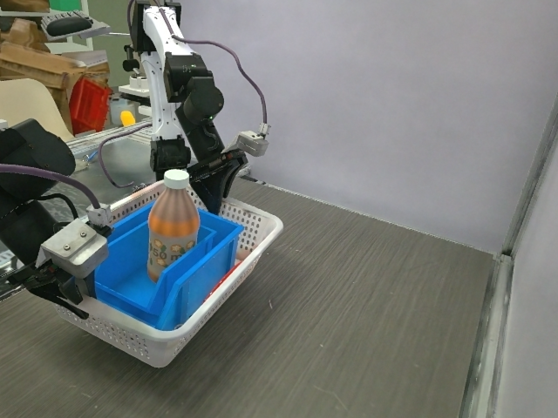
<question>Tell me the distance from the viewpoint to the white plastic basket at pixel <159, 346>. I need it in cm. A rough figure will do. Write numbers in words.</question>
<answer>fifty-three centimetres</answer>
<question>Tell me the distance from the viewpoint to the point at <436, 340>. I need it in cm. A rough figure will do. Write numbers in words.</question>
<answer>seventy centimetres</answer>
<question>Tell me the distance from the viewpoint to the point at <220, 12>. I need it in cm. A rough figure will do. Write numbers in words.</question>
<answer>one hundred seventeen centimetres</answer>
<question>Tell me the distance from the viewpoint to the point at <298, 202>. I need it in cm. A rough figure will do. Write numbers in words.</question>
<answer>one hundred twelve centimetres</answer>
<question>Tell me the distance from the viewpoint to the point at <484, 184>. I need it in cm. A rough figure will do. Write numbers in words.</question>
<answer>one hundred centimetres</answer>
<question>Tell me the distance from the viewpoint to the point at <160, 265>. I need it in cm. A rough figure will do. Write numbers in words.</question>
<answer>sixty-eight centimetres</answer>
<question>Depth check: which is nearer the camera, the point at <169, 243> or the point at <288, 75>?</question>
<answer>the point at <169, 243></answer>
